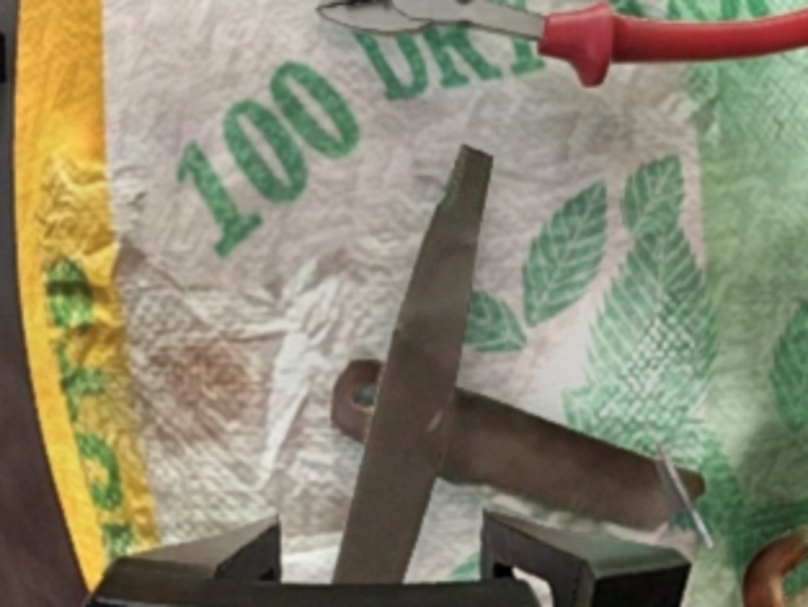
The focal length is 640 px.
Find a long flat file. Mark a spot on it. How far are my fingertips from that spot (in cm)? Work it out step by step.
Where the fingertips would meet: at (380, 537), depth ~ 16.2 cm
Long flat file: at (398, 502), depth ~ 19.2 cm
Forward = object depth - fingertip depth = 19.2 - 16.2 = 3.0 cm
Right of the fingertips ~ 0.7 cm
Down from the fingertips ~ 0.2 cm
Straight-line distance = sqrt(forward**2 + right**2 + down**2) = sqrt(3.0**2 + 0.7**2 + 0.2**2) = 3.1 cm
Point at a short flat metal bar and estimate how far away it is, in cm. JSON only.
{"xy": [486, 432], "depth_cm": 19.7}
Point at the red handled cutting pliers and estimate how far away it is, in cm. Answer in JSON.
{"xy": [597, 37], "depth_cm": 17.4}
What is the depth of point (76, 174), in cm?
20.3
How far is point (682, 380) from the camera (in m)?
0.203
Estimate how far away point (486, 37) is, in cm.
19.9
